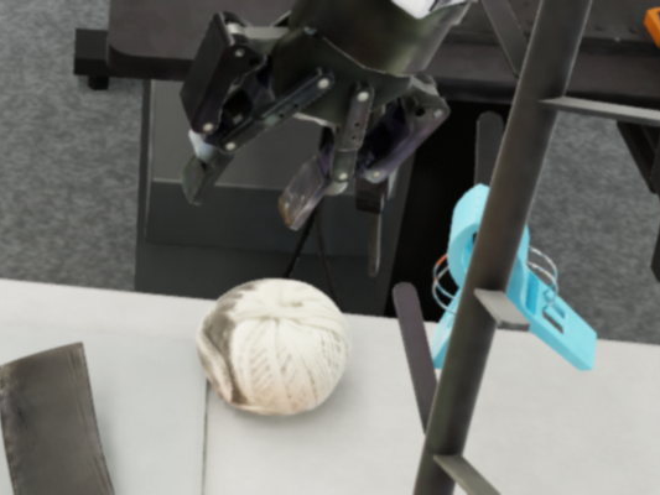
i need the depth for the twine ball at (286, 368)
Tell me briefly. About 1.14 m.
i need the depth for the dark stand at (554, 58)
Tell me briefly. About 0.78 m.
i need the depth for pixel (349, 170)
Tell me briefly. About 1.05 m.
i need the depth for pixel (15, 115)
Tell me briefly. About 2.59 m.
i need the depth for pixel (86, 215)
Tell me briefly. About 2.45 m.
